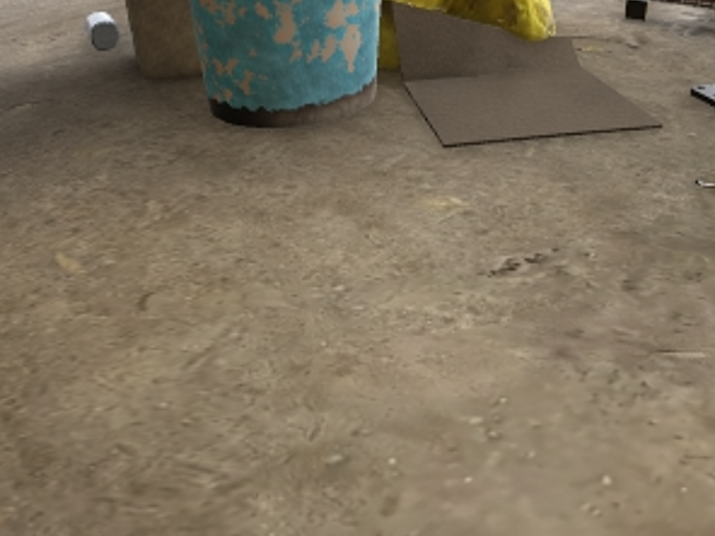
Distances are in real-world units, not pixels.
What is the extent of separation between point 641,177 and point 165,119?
1.817 ft

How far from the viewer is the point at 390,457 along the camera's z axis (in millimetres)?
359

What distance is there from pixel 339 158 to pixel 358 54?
0.148 metres

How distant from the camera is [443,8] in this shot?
905 millimetres

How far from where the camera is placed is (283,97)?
0.746 meters

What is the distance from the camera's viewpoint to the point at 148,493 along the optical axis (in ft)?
1.134

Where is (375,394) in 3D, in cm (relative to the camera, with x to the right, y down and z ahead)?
(0.9, 7.4, 40.1)

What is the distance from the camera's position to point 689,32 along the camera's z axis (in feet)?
3.520

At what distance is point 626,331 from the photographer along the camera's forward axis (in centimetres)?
42.9

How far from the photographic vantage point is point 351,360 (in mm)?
428

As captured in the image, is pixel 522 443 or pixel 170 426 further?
pixel 170 426

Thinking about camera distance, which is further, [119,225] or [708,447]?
[119,225]

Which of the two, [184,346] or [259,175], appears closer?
[184,346]

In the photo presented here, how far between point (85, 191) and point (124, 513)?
40.6 centimetres

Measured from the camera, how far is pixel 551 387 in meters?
0.393

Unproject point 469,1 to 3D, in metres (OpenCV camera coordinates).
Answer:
(0.147, -0.372, 0.908)

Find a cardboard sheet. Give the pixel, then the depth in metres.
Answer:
[462, 100], 0.804 metres

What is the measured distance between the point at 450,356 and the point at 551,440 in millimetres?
91
